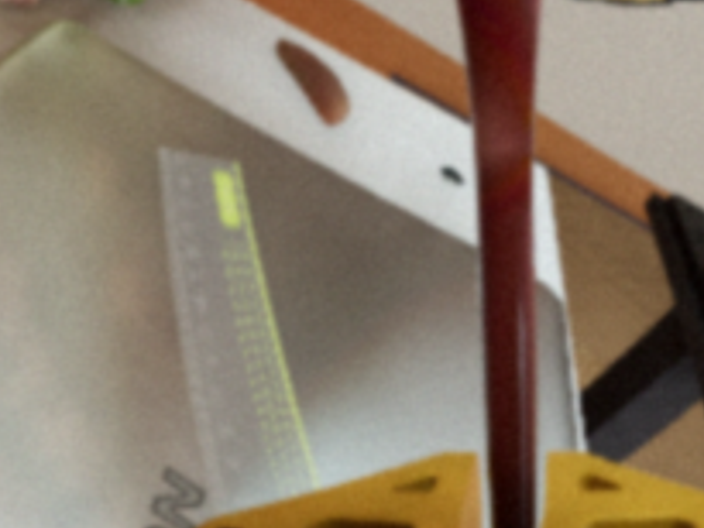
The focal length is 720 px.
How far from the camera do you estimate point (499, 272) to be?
2.88 inches

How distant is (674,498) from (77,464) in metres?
0.14

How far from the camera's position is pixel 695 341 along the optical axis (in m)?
0.37

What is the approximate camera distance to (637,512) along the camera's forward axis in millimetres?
65

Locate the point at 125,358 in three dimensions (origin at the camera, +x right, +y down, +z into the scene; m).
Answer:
(-0.060, 0.026, 0.184)

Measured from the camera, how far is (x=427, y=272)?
270 millimetres

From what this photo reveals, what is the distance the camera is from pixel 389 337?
0.24 metres

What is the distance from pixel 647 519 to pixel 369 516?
2.7cm

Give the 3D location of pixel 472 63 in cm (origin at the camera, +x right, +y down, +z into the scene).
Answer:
(1.2, -2.0, 7.0)

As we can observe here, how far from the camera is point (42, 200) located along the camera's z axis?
0.663 feet

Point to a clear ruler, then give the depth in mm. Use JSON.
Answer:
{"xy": [211, 269], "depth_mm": 218}

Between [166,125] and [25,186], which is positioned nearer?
[25,186]

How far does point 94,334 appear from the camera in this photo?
0.18m

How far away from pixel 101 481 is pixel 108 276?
0.06m

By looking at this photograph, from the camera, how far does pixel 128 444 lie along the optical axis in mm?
169

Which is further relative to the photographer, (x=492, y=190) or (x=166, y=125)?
(x=166, y=125)

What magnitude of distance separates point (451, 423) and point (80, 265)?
0.12 meters

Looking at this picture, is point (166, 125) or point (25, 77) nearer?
point (25, 77)
